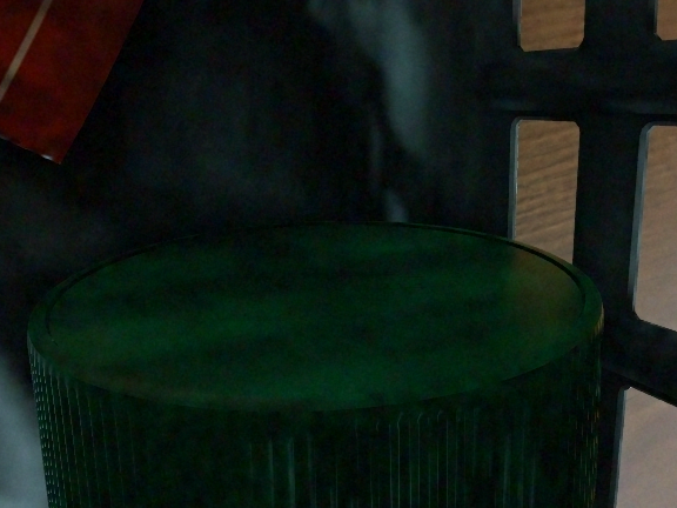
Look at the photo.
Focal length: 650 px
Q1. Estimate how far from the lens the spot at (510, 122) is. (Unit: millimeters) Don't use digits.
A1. One hundred one millimetres.

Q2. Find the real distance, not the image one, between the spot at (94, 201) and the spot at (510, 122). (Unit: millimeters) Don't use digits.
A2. Sixty-six millimetres.

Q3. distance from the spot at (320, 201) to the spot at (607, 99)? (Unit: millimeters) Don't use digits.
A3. Fifty millimetres.

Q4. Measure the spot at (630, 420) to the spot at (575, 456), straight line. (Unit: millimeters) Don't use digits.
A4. One hundred fifty-eight millimetres.

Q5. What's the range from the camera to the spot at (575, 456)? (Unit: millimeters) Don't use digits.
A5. Sixty-two millimetres.

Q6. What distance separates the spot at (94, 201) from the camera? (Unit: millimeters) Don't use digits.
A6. One hundred millimetres.

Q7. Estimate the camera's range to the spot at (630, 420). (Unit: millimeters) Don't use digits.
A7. Two hundred one millimetres.

